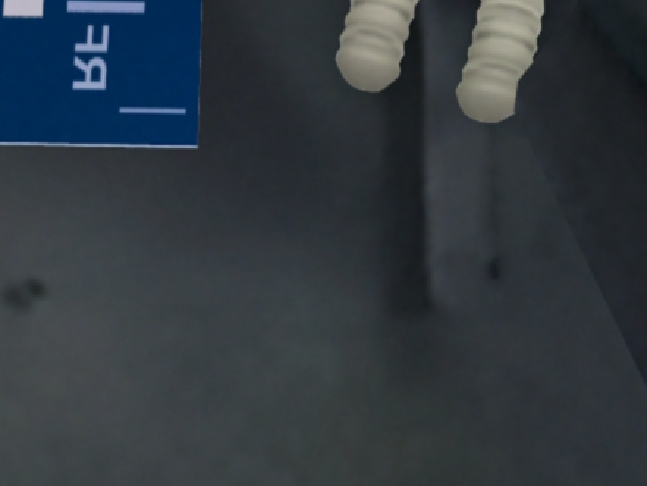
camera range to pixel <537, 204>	189 millimetres
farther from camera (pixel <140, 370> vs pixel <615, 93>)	Pixel <140, 370>
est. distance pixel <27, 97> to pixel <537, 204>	82 millimetres
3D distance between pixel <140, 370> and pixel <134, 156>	34 millimetres
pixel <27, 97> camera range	185 millimetres
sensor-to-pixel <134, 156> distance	187 millimetres
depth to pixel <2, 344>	179 millimetres
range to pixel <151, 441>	177 millimetres
